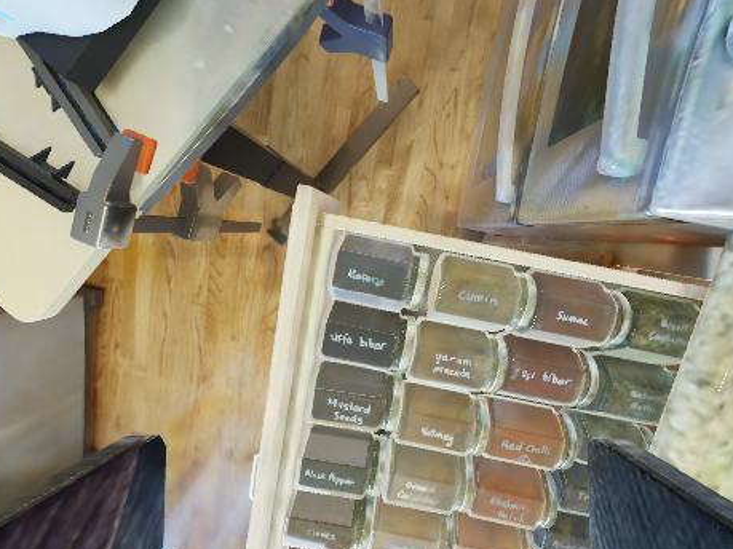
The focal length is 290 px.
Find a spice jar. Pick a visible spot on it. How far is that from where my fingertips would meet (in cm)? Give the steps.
Where the fingertips would meet: pixel (377, 464), depth ≈ 6.2 cm
Spice jar: pixel (331, 385), depth ≈ 32.3 cm
Forward = object depth − fingertip depth = 32.3 − 6.2 = 26.1 cm
Right of the fingertips ≈ -6.2 cm
Down from the fingertips ≈ 7.9 cm
Straight-line distance = √(forward² + right² + down²) = √(26.1² + (-6.2)² + 7.9²) = 28.0 cm
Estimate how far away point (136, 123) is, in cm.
28.0
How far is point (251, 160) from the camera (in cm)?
51.0
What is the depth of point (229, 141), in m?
0.427
